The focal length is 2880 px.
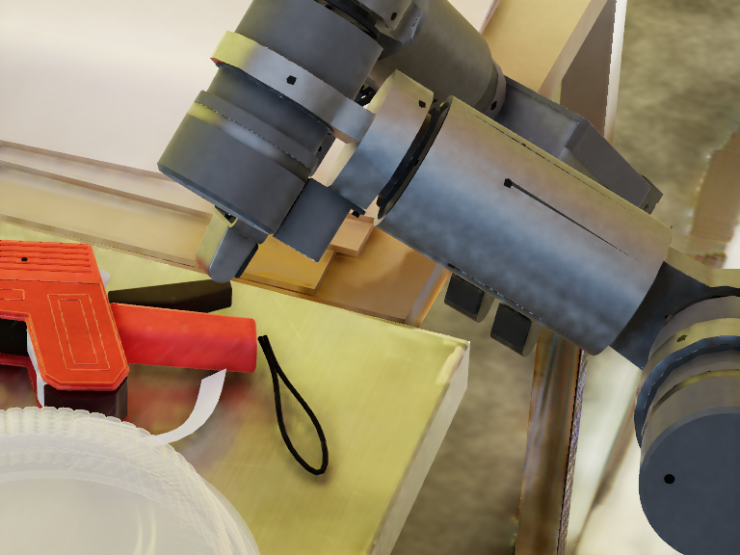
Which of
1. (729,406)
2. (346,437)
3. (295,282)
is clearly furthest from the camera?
(295,282)

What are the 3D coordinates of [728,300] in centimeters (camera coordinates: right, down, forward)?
(15.4, 1.0, 123.7)

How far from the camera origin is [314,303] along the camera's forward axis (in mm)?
1724

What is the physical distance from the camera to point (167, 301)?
5.511ft

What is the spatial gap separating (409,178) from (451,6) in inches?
4.12

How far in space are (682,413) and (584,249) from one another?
0.11 metres

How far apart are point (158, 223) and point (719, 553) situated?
705mm

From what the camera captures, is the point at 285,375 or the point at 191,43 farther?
the point at 191,43

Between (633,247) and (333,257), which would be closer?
(633,247)

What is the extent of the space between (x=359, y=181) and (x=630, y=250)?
0.393 feet

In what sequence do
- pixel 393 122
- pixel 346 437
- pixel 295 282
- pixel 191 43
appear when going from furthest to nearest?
pixel 191 43 > pixel 295 282 > pixel 346 437 > pixel 393 122

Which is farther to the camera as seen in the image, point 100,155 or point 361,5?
point 100,155

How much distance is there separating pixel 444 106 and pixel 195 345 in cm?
42.5

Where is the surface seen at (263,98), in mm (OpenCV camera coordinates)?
(-45, -76, 1219)

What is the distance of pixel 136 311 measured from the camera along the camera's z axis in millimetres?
1662

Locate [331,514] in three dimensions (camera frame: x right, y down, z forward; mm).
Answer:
(-21, 131, 1592)

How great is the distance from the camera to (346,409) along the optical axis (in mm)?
1656

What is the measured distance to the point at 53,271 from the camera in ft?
5.50

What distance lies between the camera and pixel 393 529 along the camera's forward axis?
161.8cm

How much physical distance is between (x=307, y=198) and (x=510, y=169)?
0.291 ft

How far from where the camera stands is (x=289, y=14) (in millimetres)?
1220

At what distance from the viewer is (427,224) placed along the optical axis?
48.48 inches

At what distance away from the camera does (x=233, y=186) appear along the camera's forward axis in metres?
1.22
